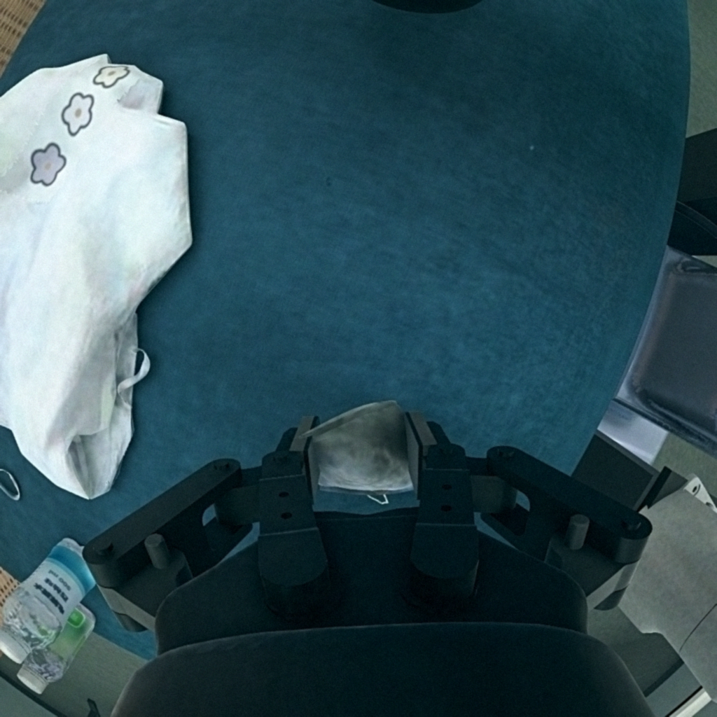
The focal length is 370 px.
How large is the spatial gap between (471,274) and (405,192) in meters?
0.07

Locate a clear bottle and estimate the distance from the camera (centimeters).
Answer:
(58, 597), 21.2 centimeters

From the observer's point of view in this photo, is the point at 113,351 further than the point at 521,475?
Yes

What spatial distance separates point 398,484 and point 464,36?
31.3cm

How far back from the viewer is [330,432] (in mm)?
136

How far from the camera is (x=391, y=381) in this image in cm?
25.3

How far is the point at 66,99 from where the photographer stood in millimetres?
159

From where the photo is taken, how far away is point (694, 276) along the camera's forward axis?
1.110ft

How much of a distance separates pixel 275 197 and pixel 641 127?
1.054 ft

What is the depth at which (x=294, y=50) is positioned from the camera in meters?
0.20

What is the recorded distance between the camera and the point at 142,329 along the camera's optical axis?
0.793 feet

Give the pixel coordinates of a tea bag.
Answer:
[357, 450]

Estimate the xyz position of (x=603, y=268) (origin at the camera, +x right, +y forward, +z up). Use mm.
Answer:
(192, 239, 71)

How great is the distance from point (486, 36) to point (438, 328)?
9.52 inches

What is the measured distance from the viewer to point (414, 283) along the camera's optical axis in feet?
0.79

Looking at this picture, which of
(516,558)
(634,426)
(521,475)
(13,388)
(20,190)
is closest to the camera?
(516,558)

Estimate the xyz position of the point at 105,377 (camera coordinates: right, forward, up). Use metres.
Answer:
(-0.178, 0.217, -0.013)

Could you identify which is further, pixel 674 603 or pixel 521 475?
pixel 674 603

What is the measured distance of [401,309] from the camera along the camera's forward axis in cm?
24.3
